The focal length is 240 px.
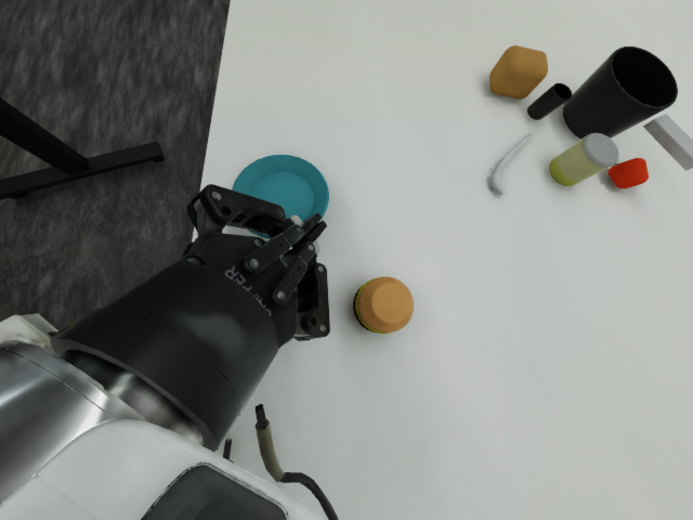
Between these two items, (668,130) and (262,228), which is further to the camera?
(668,130)

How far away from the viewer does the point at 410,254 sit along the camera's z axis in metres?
0.284

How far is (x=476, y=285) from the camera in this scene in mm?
284

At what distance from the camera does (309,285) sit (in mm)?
207

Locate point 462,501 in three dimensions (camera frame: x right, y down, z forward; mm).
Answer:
(110, 228, 229)

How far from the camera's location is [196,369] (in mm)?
85

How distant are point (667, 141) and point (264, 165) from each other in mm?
489

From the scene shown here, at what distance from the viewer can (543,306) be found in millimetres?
288

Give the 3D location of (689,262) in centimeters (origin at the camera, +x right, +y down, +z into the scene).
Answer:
(46.3, 0.4, 32.8)

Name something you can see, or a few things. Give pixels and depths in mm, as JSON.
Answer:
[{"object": "black beaker", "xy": [547, 101], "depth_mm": 330}, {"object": "toy loaf", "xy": [523, 69], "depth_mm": 320}, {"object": "green can", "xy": [566, 171], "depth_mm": 316}, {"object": "red block", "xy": [630, 170], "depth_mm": 319}, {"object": "black container", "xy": [619, 107], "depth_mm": 305}, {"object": "spoon", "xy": [497, 185], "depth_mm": 310}]

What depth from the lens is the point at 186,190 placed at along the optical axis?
1.104 metres

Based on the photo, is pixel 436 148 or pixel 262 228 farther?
pixel 436 148

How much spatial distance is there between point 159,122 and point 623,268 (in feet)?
5.451

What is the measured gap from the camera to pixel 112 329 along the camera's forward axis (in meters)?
0.081

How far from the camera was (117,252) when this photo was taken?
1.005 m

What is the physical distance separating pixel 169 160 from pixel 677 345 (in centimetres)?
158.5

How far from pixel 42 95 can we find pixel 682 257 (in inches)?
85.73
